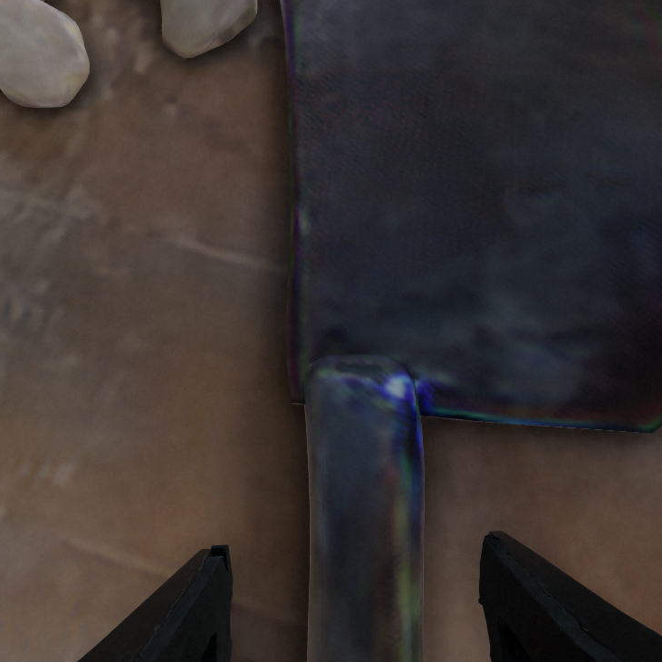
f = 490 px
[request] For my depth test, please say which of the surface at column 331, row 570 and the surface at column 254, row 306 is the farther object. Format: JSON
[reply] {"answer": "surface at column 254, row 306"}
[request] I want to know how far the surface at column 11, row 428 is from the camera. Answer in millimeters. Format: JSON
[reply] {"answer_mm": 124}
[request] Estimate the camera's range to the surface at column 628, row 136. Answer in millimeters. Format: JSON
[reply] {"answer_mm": 124}
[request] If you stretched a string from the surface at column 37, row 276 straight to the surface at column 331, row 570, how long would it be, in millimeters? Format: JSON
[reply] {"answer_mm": 107}
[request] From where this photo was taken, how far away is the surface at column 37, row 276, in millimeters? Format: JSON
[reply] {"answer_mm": 132}
